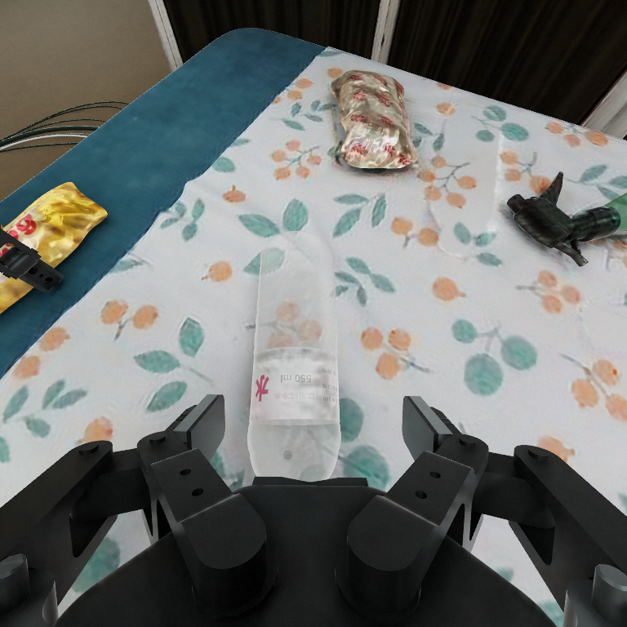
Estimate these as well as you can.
estimated depth of the shiny snack packet @ column 367, row 136 - 0.32 meters
the translucent bottle @ column 305, row 449 camera range - 0.17 meters
depth at the spot at pixel column 522, row 551 - 0.20 meters
straight-line distance the translucent bottle @ column 305, row 449 to the shiny snack packet @ column 367, row 136 - 0.32 meters
the spot at pixel column 493, row 317 z-depth - 0.27 meters
